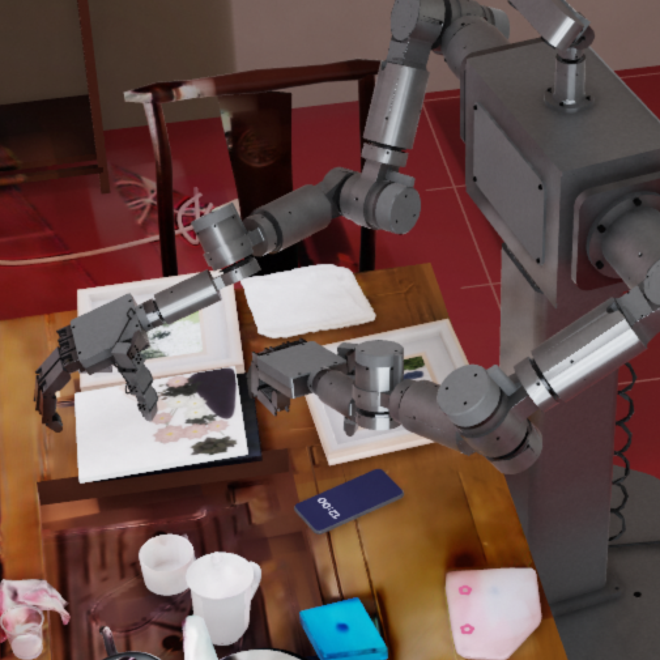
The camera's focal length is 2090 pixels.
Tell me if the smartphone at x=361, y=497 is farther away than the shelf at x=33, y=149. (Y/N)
N
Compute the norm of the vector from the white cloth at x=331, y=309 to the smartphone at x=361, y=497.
0.46 meters
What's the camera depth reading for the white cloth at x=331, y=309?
3.42 meters
